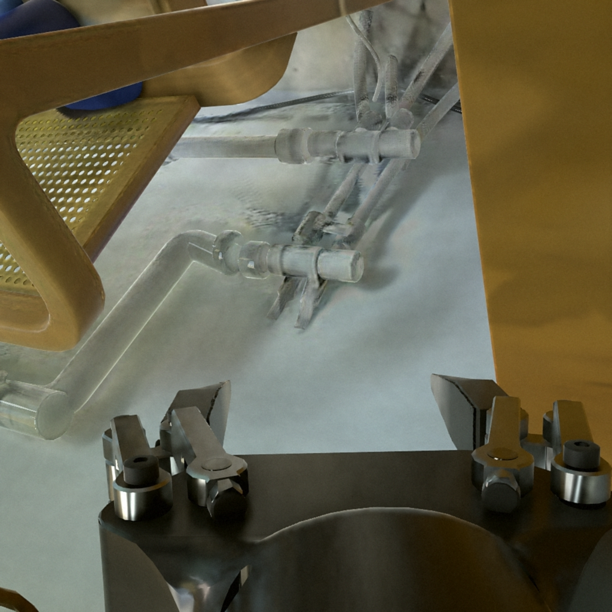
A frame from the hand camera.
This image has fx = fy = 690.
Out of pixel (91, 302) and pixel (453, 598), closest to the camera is pixel (453, 598).
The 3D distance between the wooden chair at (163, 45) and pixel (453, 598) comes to 22in.
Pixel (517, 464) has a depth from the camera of 5in.
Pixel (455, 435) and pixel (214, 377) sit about 22in from each other.
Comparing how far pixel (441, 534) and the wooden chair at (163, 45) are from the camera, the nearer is pixel (441, 534).
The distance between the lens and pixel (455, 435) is 8in.
